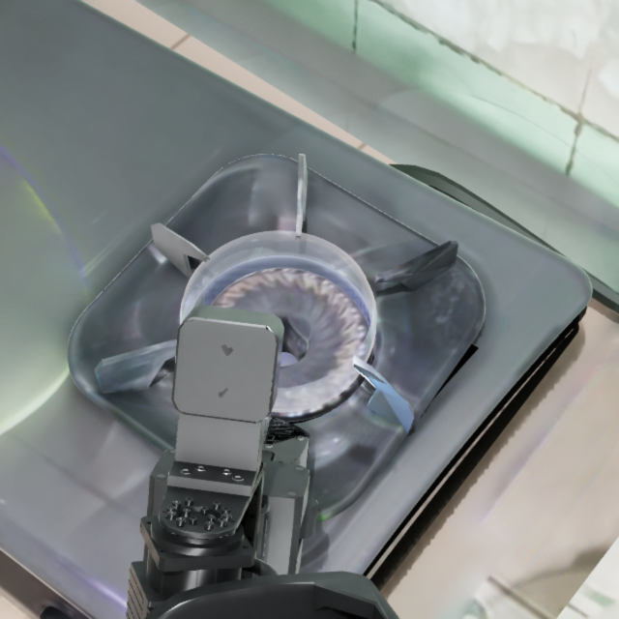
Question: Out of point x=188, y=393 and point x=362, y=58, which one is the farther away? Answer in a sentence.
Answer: From the camera's viewpoint, the farther of point x=188, y=393 and point x=362, y=58 is point x=362, y=58.

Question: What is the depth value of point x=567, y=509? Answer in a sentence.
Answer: Point x=567, y=509 is at a depth of 107 cm.

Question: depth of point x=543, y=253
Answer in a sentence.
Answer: Measured from the camera, point x=543, y=253 is 101 cm away.

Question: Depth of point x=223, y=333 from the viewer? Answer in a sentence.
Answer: In camera coordinates, point x=223, y=333 has a depth of 66 cm.

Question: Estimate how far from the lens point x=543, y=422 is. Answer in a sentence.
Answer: Measured from the camera, point x=543, y=422 is 111 cm away.

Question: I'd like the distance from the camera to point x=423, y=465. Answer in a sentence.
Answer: The camera sees point x=423, y=465 at a depth of 90 cm.

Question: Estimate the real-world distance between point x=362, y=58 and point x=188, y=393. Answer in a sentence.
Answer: Point x=362, y=58 and point x=188, y=393 sit about 58 cm from each other.

